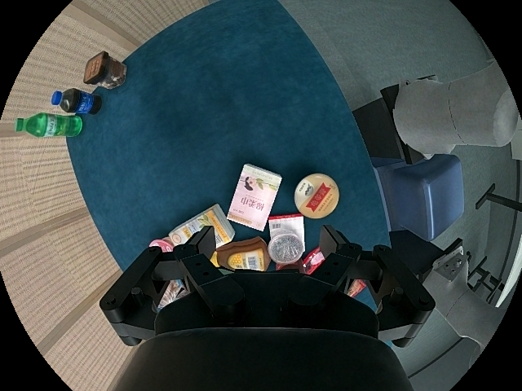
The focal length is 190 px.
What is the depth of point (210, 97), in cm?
31.4
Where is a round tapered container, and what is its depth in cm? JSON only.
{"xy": [309, 202], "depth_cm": 29.9}
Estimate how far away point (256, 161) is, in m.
0.338
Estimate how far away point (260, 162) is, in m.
0.338
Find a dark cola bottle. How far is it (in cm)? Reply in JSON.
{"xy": [84, 105], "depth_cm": 25.9}
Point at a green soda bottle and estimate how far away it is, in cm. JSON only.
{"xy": [63, 125], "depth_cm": 25.8}
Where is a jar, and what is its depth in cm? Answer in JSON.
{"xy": [112, 70], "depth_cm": 25.3}
